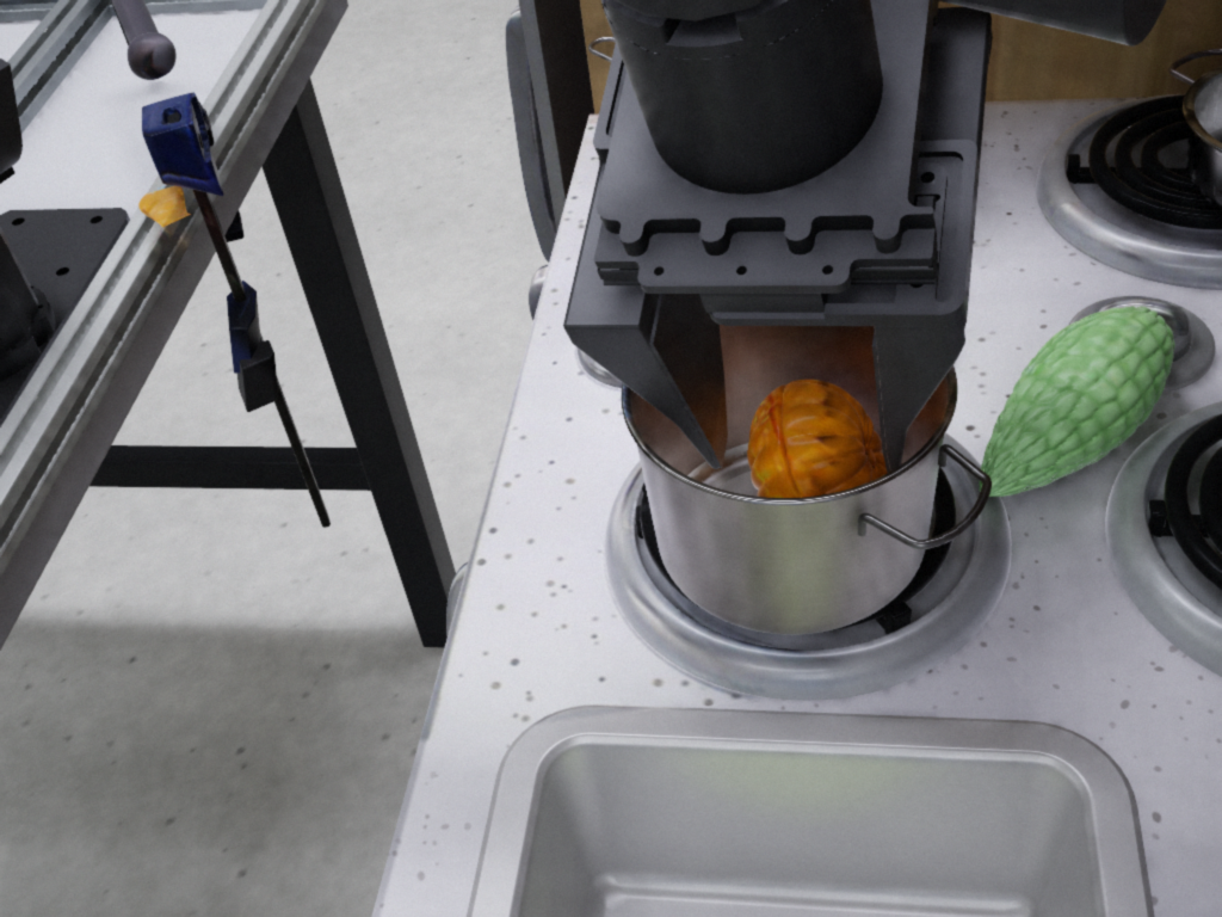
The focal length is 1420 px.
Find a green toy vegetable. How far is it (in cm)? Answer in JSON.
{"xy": [1073, 412], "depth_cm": 45.0}
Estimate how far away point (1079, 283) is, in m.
0.546
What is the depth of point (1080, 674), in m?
0.417
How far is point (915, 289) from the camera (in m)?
0.327
